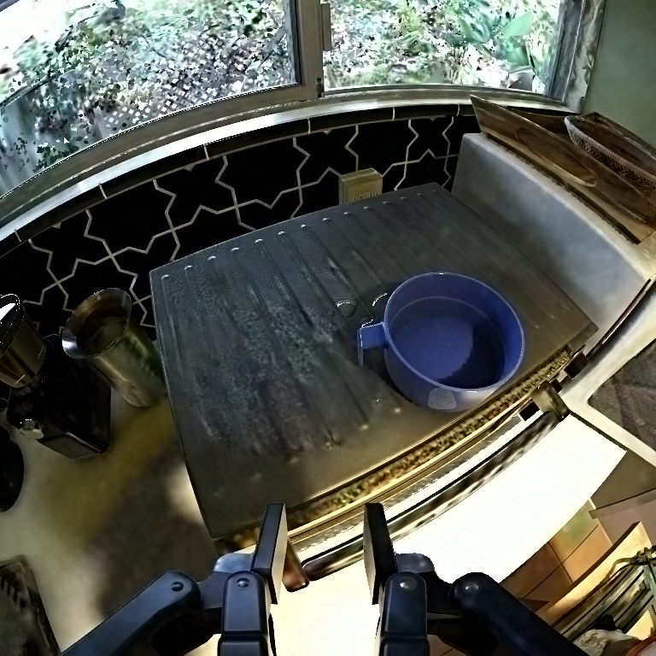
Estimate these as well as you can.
What's the depth to point column 293, row 642?
about 30.0cm
Which one is less deep in the scene, the wooden tray @ column 640, row 211 or the metal container @ column 129, row 358?
the wooden tray
Say which is nearer to the lens: point column 48, row 504 or the blue cup @ column 426, row 341.
the blue cup @ column 426, row 341
Distance of point column 530, row 269 from the lens?
about 33.0cm
What's the distance to point column 130, row 382 from the camera position?
about 45.3cm
